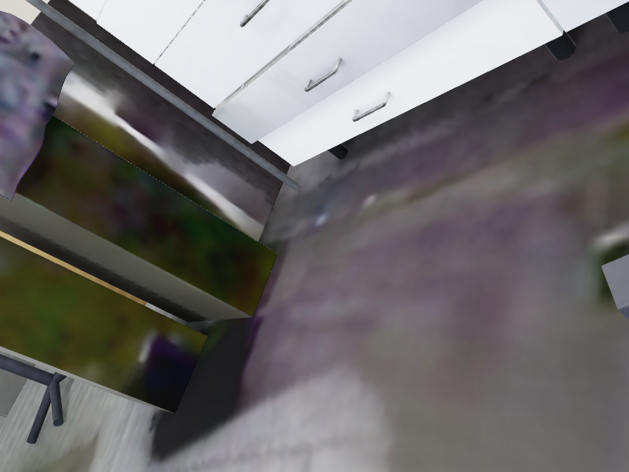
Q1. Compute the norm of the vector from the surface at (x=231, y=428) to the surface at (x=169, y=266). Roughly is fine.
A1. 42 centimetres

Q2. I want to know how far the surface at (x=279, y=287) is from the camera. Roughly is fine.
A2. 137 centimetres

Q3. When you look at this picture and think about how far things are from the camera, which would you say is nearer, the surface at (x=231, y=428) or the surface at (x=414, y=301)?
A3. The surface at (x=414, y=301)

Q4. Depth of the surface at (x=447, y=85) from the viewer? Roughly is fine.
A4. 99 centimetres

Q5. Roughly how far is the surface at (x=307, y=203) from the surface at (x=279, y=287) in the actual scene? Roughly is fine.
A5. 28 centimetres

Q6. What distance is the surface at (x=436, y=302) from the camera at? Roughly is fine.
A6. 89 centimetres

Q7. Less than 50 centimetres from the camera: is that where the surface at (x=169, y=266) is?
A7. No

